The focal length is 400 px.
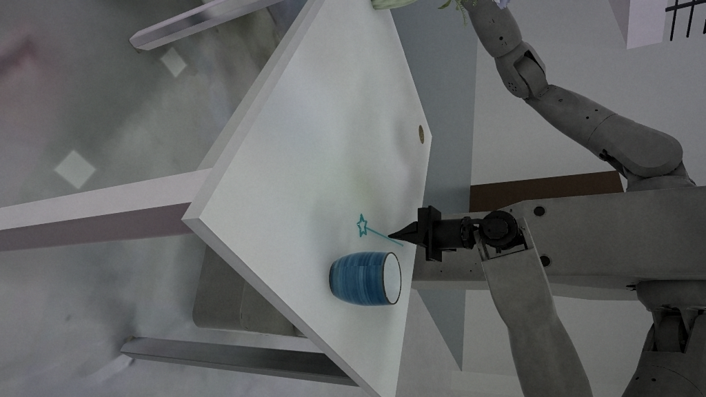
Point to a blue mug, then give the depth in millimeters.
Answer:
(349, 284), 574 millimeters

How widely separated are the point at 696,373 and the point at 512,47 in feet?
2.872

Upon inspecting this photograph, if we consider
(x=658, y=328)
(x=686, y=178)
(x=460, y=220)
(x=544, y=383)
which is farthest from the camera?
(x=686, y=178)

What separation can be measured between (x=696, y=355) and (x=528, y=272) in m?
0.423

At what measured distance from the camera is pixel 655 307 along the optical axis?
0.877 metres

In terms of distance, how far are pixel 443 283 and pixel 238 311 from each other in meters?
0.592

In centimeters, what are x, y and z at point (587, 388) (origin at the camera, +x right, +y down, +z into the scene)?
(37.3, 30.2, 63.9)

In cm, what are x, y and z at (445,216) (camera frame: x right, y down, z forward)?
(25.5, 5.1, 111.2)

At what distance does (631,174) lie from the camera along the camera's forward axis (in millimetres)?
996

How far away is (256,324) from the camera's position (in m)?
1.221

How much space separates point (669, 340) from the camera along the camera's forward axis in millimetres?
842

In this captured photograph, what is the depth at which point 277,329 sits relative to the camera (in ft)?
4.304

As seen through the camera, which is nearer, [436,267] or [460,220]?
[460,220]

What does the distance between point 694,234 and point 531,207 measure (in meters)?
0.305

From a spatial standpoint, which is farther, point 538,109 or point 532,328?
point 538,109

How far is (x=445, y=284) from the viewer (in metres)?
1.111

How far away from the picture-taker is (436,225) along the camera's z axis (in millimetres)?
766

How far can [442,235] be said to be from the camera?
753 millimetres
